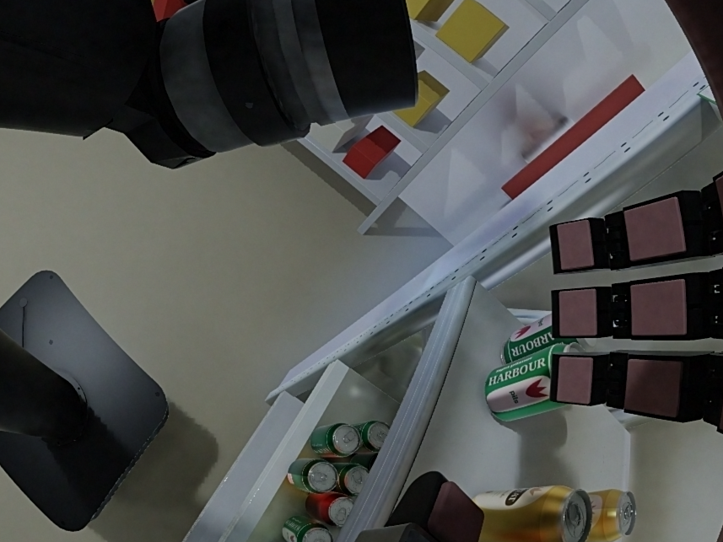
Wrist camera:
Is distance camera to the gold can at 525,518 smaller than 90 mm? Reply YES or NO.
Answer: NO
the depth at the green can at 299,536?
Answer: around 438 mm
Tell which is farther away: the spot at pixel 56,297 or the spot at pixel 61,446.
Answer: the spot at pixel 56,297
